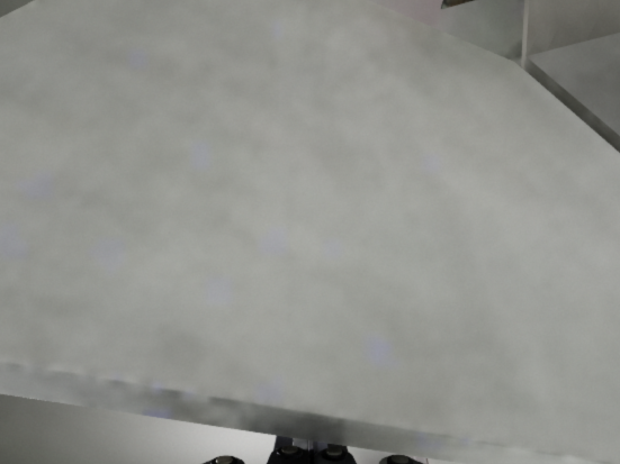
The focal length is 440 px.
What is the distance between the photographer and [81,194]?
15.9cm

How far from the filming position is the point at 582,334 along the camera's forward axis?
0.21 meters

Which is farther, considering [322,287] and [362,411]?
[322,287]

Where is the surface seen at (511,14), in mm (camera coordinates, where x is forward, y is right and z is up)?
(1155, 538, 583)

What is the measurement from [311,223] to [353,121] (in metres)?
0.13

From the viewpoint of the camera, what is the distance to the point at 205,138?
21.8 centimetres

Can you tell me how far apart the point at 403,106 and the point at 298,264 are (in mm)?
245

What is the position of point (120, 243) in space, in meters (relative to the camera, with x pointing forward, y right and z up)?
(0.149, -0.065, -0.004)

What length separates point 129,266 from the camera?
0.14 metres

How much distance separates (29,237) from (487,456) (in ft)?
0.56

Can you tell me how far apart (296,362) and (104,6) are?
0.939ft

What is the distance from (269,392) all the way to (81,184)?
104 millimetres

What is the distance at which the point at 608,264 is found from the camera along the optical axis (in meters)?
0.28

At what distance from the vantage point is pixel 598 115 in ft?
1.97

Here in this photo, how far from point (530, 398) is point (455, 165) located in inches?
7.24

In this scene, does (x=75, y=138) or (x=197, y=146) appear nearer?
(x=75, y=138)

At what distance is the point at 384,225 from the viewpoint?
0.22m

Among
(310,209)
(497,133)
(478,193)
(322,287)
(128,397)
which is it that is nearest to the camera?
(128,397)

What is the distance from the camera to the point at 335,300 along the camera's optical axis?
168 millimetres

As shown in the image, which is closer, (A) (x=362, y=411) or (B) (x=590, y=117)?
(A) (x=362, y=411)

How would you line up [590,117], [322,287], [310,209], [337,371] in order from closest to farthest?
[337,371] → [322,287] → [310,209] → [590,117]

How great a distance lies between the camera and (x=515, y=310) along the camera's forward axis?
20.8 centimetres

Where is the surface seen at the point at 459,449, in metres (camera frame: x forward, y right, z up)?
(0.149, 0.050, -0.073)
